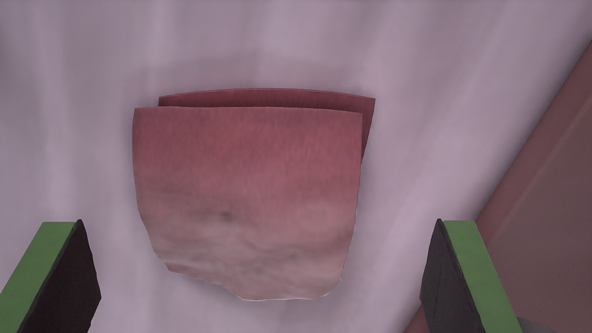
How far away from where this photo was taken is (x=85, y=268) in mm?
128

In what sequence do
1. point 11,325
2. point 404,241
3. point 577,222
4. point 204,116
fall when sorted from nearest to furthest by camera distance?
point 11,325, point 204,116, point 577,222, point 404,241

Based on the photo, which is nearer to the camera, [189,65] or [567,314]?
[189,65]

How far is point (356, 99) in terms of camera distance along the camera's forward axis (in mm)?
129

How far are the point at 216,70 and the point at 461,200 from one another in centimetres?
7.5

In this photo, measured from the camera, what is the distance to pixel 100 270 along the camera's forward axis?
17.1 centimetres

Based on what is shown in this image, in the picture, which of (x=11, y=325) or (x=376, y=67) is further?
(x=376, y=67)

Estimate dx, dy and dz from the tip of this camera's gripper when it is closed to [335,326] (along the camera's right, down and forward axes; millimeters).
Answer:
(22, 38, 52)

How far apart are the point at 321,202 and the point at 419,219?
1.66 inches

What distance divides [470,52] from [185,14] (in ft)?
0.199

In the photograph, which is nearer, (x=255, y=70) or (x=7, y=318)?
(x=7, y=318)

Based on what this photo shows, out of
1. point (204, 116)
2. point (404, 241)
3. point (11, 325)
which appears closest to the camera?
point (11, 325)

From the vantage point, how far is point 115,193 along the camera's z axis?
14.9 cm

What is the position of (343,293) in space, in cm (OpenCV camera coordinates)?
(1.5, 4.1, 18.1)

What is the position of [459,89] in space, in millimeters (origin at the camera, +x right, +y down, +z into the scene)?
(37, -17, 130)

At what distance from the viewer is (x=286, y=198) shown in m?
0.127

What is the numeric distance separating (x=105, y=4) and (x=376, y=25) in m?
0.055

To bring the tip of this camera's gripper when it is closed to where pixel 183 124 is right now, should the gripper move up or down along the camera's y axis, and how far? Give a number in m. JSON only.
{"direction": "up", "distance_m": 0.025}

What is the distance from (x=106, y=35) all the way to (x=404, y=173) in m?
0.078

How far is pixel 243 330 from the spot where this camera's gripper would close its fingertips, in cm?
6.6

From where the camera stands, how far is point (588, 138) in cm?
12.4

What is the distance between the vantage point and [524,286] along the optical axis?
161 millimetres

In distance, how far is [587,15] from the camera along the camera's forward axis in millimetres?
117

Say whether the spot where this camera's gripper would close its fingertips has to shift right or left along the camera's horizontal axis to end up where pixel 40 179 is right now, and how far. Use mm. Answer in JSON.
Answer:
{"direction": "left", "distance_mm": 57}

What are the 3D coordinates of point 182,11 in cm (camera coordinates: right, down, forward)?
(-2.3, -3.1, 11.4)

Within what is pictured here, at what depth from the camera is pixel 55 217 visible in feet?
0.510

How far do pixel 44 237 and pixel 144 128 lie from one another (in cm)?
3.2
